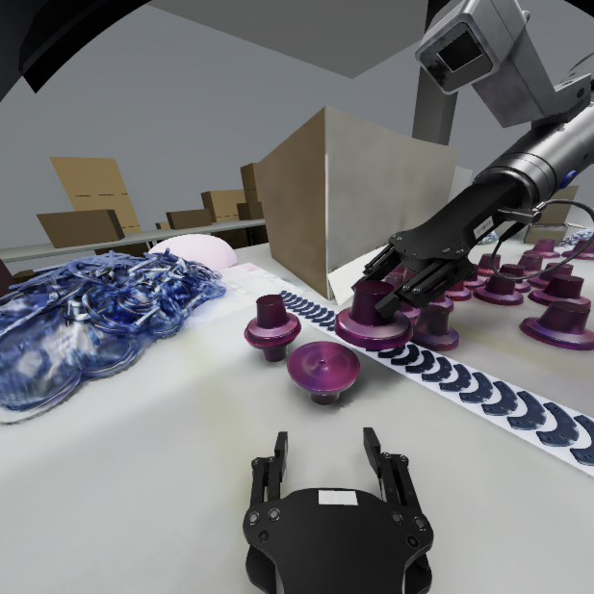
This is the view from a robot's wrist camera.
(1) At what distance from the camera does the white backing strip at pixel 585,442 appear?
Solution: ~0.181 metres
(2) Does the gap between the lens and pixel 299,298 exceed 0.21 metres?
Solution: yep
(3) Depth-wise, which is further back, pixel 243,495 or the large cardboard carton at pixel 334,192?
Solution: the large cardboard carton at pixel 334,192
